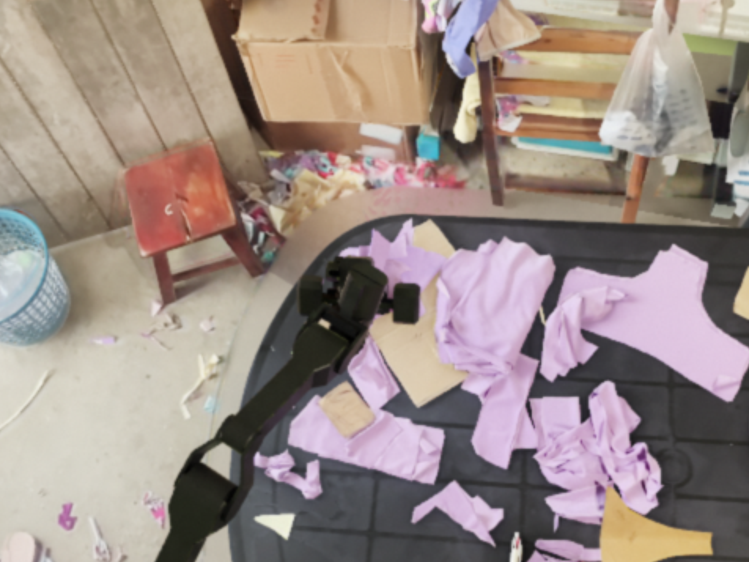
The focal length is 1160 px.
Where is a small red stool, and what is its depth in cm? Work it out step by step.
Pixel: (192, 183)
Edge pixels: (170, 154), (207, 273)
Apparent size = √((207 − 170)² + (273 − 154)²) = 125 px
Real size ≈ 27.9 cm
Distance = focal length × real size ÷ apparent size = 1160 × 27.9 ÷ 125 = 258.9 cm
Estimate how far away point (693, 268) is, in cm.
186.7
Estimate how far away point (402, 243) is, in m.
1.89
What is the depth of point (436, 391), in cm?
180.0
